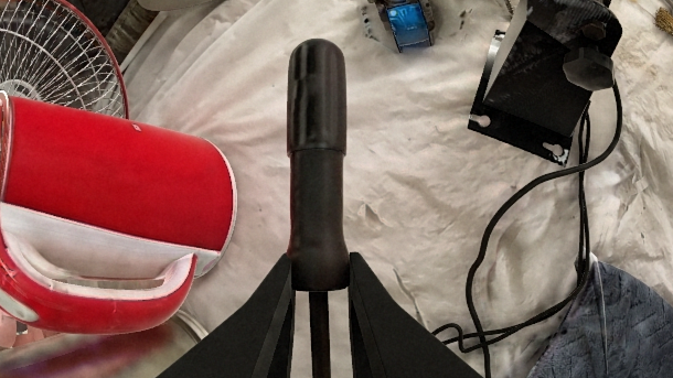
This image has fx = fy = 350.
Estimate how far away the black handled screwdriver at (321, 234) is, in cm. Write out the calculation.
True size ≈ 1.6 cm
Edge pixels: (290, 234), (343, 234)
Size in the image = 343 − 290 = 53 px
Depth = focal length × true size / size in the image = 350 × 1.6 / 53 = 10.6 cm
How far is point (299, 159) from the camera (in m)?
0.105
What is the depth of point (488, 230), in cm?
22.6
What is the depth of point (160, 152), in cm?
27.5
